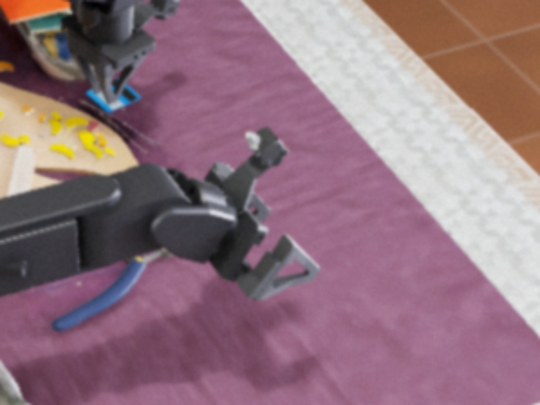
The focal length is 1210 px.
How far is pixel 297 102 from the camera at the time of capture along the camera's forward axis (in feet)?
5.222

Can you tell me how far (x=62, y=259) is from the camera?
3.484ft

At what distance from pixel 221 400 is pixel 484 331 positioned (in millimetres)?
312

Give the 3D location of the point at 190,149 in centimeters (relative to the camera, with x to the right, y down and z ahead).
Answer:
(-9.9, -6.6, 149.9)

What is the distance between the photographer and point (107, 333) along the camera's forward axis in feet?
4.172

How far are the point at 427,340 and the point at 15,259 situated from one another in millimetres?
497

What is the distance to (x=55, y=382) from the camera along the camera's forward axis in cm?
121.6

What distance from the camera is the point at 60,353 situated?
1.244 meters

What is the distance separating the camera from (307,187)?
4.848 ft

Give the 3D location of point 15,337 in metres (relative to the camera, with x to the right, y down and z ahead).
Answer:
(-0.268, 0.142, 1.250)

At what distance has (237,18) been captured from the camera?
170.7 centimetres

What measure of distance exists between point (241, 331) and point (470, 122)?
19.11 inches

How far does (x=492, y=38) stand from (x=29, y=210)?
218.0cm

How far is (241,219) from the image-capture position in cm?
114.9
